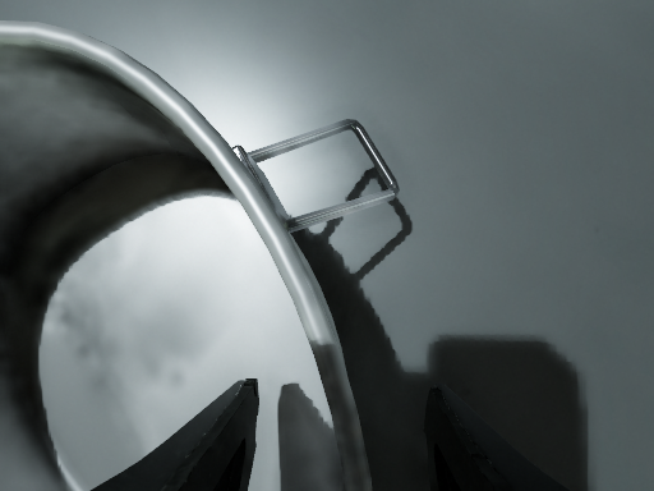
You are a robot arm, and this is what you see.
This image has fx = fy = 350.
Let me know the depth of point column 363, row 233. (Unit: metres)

about 0.125 metres

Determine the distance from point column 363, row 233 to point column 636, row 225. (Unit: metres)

about 0.094 metres

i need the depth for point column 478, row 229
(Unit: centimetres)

about 12.3 centimetres

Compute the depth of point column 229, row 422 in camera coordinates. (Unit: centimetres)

about 7.2 centimetres

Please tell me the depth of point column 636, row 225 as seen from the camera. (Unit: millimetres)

about 121 millimetres

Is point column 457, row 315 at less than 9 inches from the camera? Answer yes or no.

yes

